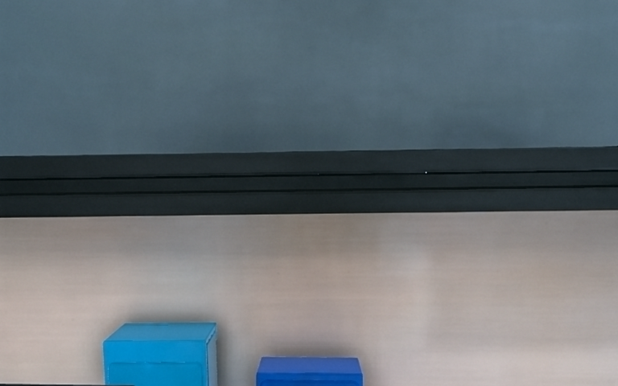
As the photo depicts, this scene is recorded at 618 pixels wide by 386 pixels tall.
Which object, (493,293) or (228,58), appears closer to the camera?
(493,293)

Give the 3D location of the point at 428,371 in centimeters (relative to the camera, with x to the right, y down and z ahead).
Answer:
(4.3, 6.4, 15.1)

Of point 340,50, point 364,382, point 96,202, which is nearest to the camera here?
point 96,202

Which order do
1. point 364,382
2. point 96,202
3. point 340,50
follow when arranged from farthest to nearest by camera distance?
1. point 340,50
2. point 364,382
3. point 96,202

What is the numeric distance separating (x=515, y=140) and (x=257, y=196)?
994mm

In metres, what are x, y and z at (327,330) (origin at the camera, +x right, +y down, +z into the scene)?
(0.007, 0.050, 0.151)

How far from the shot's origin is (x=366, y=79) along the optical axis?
3.221 ft

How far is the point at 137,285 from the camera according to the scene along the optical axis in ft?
0.498

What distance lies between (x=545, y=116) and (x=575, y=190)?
38.77 inches

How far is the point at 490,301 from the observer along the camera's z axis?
15.0cm

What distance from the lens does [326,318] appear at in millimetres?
151

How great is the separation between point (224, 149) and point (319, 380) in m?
0.905

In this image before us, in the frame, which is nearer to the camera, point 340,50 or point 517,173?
point 517,173

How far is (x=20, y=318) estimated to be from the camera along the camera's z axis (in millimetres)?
153

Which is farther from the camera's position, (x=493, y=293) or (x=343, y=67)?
(x=343, y=67)

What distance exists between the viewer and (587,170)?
134 millimetres

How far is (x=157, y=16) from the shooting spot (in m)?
0.987

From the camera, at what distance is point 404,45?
0.976 metres

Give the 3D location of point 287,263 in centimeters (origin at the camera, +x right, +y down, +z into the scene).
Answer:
(-0.8, 2.5, 15.1)

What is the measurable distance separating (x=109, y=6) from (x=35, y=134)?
357 millimetres

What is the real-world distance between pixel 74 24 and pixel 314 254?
1096mm

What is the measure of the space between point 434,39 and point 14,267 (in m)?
0.992

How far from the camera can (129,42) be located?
991 millimetres
